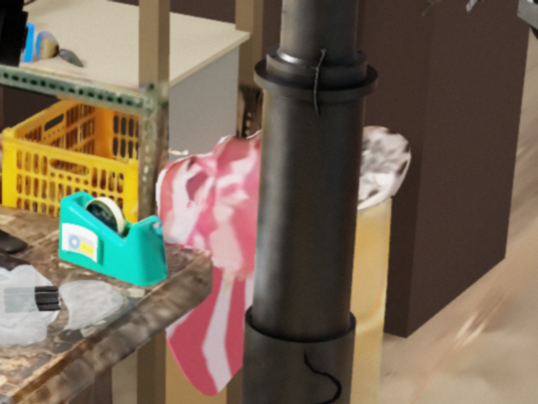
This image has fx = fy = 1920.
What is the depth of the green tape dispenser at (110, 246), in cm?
328.3
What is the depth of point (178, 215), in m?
3.364
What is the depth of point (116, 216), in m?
3.176
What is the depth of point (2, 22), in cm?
244.7
